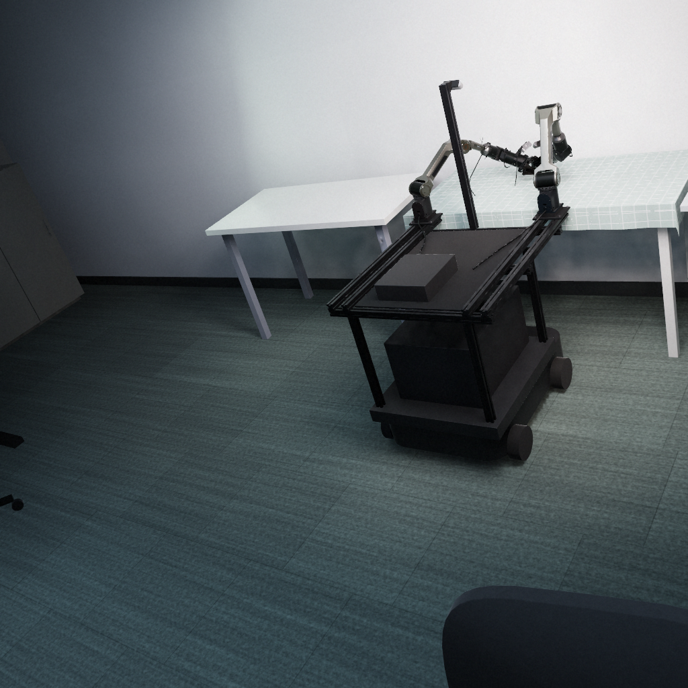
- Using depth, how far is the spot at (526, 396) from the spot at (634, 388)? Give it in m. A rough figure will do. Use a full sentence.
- The distance of the spot at (526, 396) from the spot at (634, 388) is about 0.5m.
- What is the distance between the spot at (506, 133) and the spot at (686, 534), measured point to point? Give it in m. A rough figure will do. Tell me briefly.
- Straight-line distance, the spot at (506, 133) to the spot at (686, 534): 2.1m.
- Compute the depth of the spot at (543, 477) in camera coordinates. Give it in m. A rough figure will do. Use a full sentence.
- The z-distance from the camera to the spot at (543, 477) is 2.8m.
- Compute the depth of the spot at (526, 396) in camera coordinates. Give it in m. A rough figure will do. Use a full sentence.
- In this image, the depth of the spot at (526, 396) is roughly 3.0m.
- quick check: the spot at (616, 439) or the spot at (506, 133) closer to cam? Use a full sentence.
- Looking at the spot at (616, 439) and the spot at (506, 133), the camera sits closer to the spot at (616, 439).
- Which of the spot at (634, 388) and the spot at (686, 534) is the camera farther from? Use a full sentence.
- Depth comparison of the spot at (634, 388) and the spot at (686, 534): the farther is the spot at (634, 388).
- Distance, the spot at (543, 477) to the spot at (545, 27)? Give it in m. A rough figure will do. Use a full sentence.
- From the spot at (543, 477) to the spot at (545, 27) it is 2.0m.
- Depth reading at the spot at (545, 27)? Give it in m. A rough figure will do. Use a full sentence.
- The camera is separated from the spot at (545, 27) by 3.3m.
